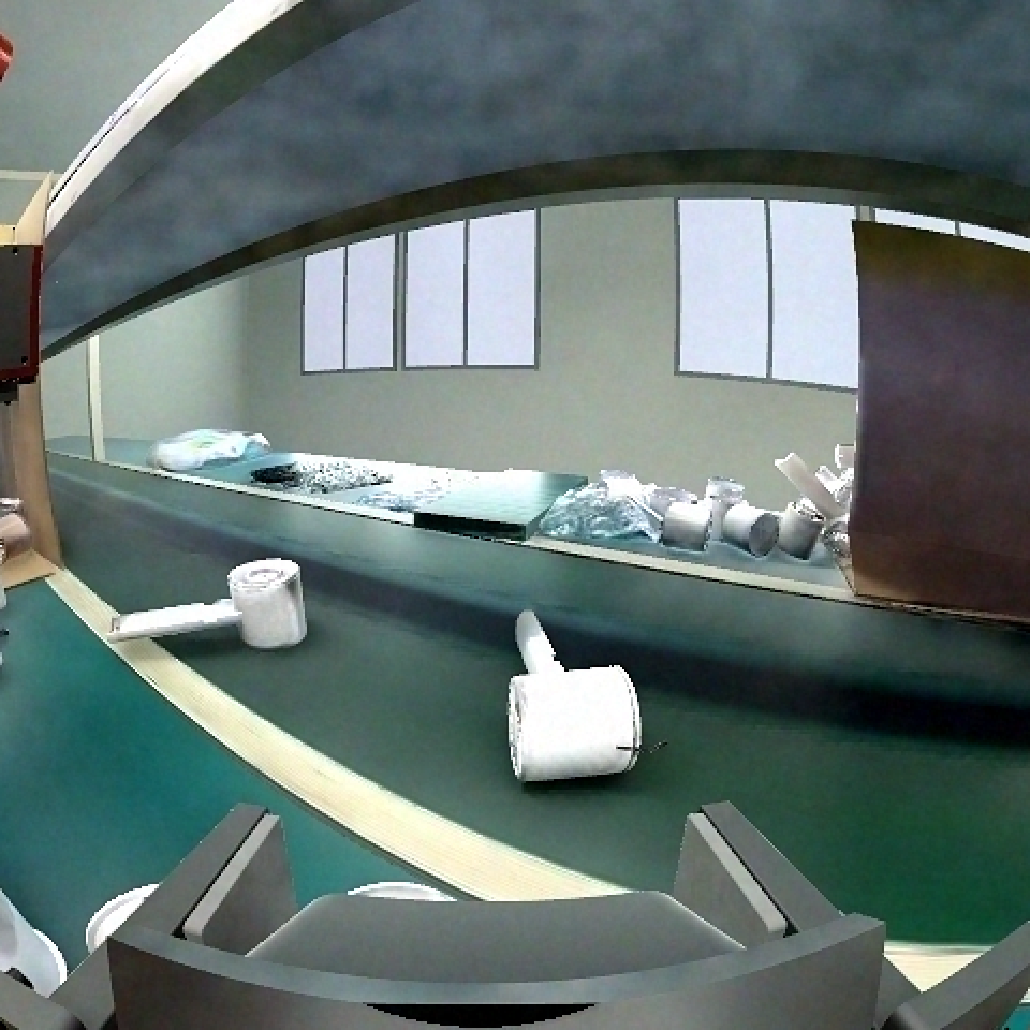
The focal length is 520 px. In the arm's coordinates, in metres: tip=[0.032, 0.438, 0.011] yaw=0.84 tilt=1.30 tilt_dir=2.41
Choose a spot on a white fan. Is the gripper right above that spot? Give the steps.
White fan: at (284, 629)
Where the gripper would land: below the image
Gap right in the image: about -0.148 m
Gap up in the image: about 0.273 m
Image right, in the arm's axes = (cos(yaw), sin(yaw)) = (cos(0.84), sin(0.84)) = (0.667, 0.745)
Image up, in the arm's axes = (-sin(yaw), cos(yaw)) = (-0.745, 0.667)
Move = gap right * image right + gap up * image up = -0.148 * (0.667, 0.745) + 0.273 * (-0.745, 0.667) = (-0.302, 0.072) m
New position = tip + move = (0.032, 0.438) + (-0.302, 0.072) = (-0.270, 0.510) m
Distance to move = sqrt((-0.302)^2 + 0.072^2) = 0.310 m
Lined up (within 0.02 m)? 0.310 >= 0.02, so no
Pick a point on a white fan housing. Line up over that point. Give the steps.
White fan housing: at (550, 726)
Where the gripper would land: below the image
Gap right in the image: about 0.032 m
Gap up in the image: about 0.132 m
Image right, in the arm's axes = (cos(yaw), sin(yaw)) = (cos(0.84), sin(0.84)) = (0.667, 0.745)
Image up, in the arm's axes = (-sin(yaw), cos(yaw)) = (-0.745, 0.667)
Move = gap right * image right + gap up * image up = 0.032 * (0.667, 0.745) + 0.132 * (-0.745, 0.667) = (-0.077, 0.112) m
New position = tip + move = (0.032, 0.438) + (-0.077, 0.112) = (-0.045, 0.550) m
Distance to move = sqrt((-0.077)^2 + 0.112^2) = 0.136 m
Lined up before the move (within 0.02 m)? 0.136 >= 0.02, so no
